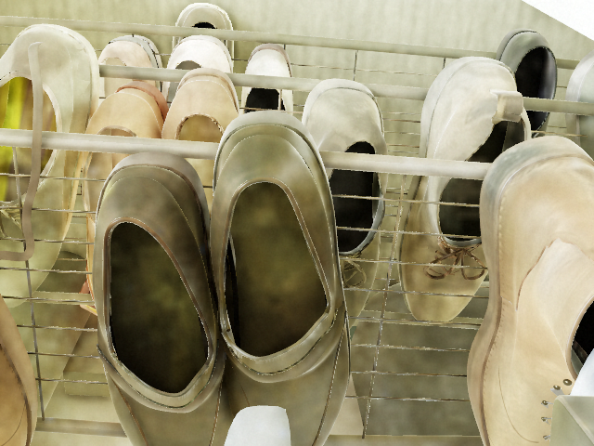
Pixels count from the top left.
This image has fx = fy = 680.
[request] Is the fingertip distance to the wire shoe rack at pixel column 436, row 165 shorter than 70 centimetres? Reply YES or NO.
[reply] YES
[request] The spot at pixel column 250, row 135, left or right of the fingertips, and how much in cm?
[reply] Left 2.6 centimetres
[request] left/right + up/down from the tool axis to the spot at pixel column 70, row 148
(Unit: cm)
[reply] Left 16.2 centimetres; up 0.1 centimetres
[request] Robot, how far are your fingertips from the dark loafer at pixel column 291, row 228 in cm?
[reply] About 38.5 centimetres
[request] Along the approach axis only, how far from the fingertips to the spot at pixel column 250, row 135 in cm?
[reply] About 34.4 centimetres
[request] Is the tool tip left of the spot at pixel column 545, row 183? Reply YES or NO.
[reply] YES
